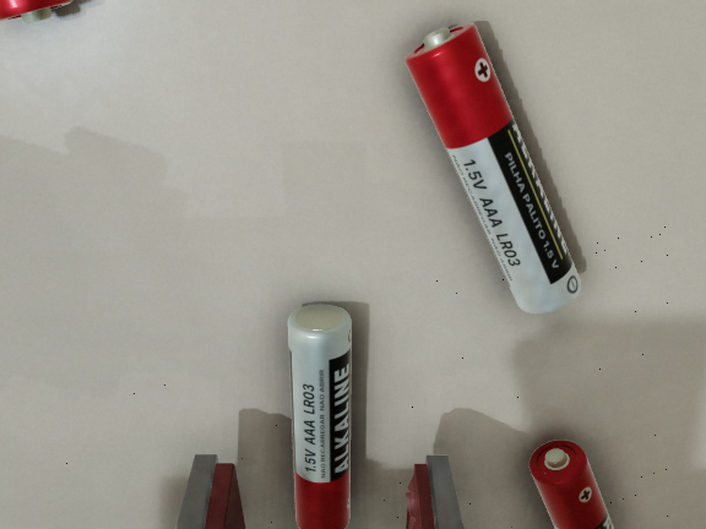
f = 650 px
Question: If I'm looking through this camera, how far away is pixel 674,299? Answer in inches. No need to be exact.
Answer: 4 inches

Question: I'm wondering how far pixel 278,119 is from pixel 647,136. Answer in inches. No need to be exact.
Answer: 2 inches

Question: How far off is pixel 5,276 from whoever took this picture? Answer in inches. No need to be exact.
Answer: 4 inches

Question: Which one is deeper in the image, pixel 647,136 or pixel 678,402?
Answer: pixel 678,402

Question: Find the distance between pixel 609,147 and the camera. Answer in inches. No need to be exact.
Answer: 4 inches

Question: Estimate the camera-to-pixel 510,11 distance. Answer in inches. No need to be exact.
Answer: 4 inches

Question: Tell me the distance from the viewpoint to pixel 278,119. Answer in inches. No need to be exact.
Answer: 4 inches

